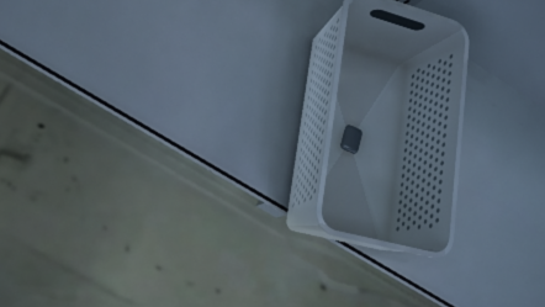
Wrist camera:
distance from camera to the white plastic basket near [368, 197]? Around 29.5 inches.
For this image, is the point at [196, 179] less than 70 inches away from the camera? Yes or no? Yes
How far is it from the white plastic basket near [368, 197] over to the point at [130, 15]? Around 12.9 inches.
